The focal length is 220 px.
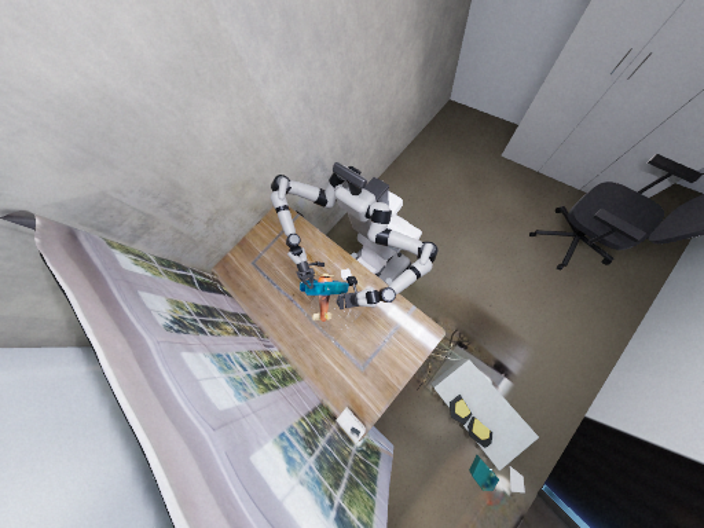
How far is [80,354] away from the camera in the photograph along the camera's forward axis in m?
1.24

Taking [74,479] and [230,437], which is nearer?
[230,437]

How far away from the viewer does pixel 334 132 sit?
175.4 cm

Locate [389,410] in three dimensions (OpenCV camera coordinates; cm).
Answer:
(32.3, 125.1, 189.0)

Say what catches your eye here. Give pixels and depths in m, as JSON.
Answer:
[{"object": "white rectangular box", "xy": [358, 429], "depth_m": 1.108}]

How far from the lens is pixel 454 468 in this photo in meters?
1.69

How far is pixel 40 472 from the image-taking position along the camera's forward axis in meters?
0.81

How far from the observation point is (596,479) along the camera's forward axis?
1333 millimetres

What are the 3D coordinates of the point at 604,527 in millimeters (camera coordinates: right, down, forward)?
(1325, 1383, 1161)

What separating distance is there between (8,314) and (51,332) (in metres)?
0.20

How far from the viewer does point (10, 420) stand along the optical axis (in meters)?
0.86

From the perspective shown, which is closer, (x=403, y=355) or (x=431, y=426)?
(x=403, y=355)

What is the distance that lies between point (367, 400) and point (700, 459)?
1566mm

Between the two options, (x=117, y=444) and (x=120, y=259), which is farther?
(x=117, y=444)

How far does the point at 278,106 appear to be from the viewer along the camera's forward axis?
131.1cm

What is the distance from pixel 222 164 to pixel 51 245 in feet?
2.56

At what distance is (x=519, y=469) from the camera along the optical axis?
162.7 cm

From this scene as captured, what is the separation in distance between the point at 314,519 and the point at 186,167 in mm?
1496
